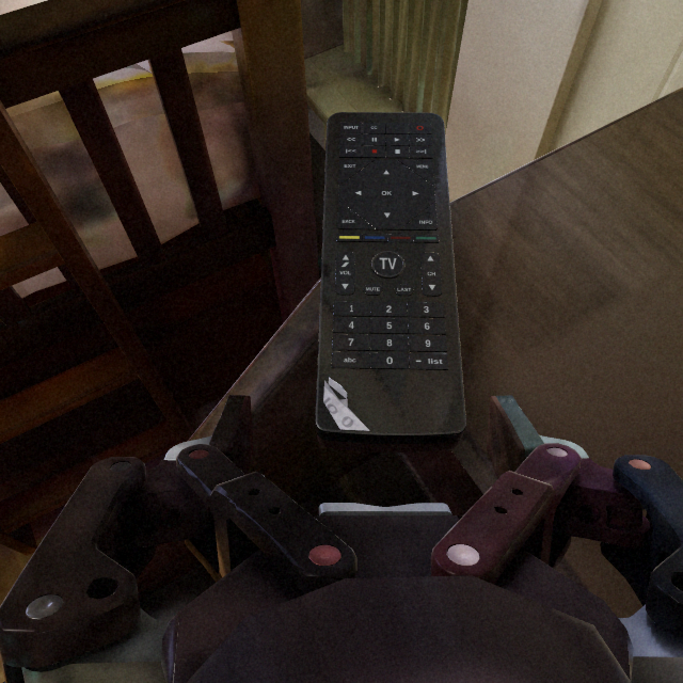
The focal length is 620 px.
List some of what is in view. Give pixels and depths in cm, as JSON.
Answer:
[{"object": "black remote control", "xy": [386, 272], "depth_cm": 24.1}]

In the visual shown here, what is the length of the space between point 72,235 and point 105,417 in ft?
2.089

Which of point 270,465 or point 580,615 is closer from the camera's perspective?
point 580,615

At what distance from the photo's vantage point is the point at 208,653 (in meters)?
0.102

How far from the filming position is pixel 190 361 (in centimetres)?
123.3

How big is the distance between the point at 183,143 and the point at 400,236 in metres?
0.604

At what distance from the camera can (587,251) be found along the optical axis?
0.277 meters

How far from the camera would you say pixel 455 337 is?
227 mm

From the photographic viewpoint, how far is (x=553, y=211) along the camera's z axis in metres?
0.288

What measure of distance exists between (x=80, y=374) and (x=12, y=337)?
0.371ft

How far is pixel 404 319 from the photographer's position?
23.0cm

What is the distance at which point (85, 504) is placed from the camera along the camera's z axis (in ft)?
0.455

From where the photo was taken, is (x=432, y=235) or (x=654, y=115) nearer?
(x=432, y=235)

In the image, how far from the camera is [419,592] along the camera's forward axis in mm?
80

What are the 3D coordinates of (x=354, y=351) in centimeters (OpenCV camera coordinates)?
(0.5, 0.4, 22.4)

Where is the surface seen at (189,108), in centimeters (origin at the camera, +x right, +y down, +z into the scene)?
(-18.1, -27.8, 73.8)

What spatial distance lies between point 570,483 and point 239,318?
1085 millimetres

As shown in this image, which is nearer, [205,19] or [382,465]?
[382,465]
